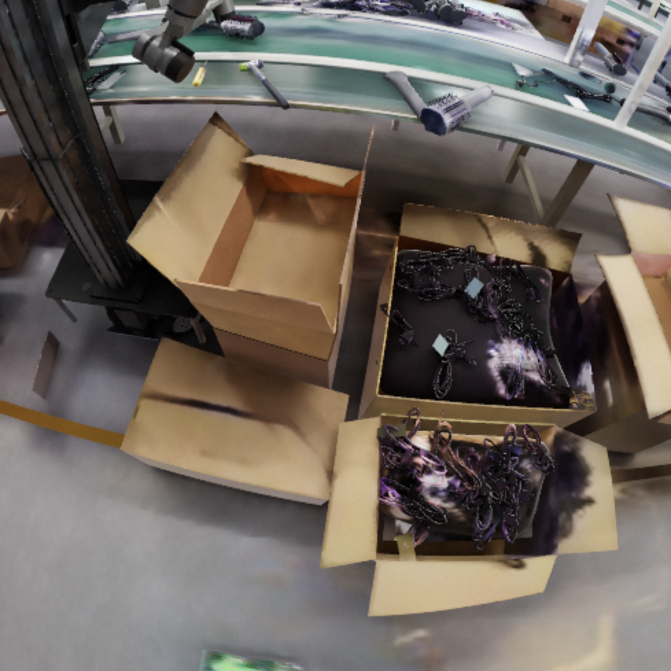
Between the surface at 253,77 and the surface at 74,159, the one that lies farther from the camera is the surface at 253,77.
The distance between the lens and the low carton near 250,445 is one hundred centimetres.
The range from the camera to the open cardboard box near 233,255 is one hundred centimetres.
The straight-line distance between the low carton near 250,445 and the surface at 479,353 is sixty-three centimetres.
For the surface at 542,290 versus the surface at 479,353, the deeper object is the surface at 542,290.
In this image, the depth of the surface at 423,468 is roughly ninety-three centimetres.
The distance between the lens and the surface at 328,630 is one hundred one centimetres.
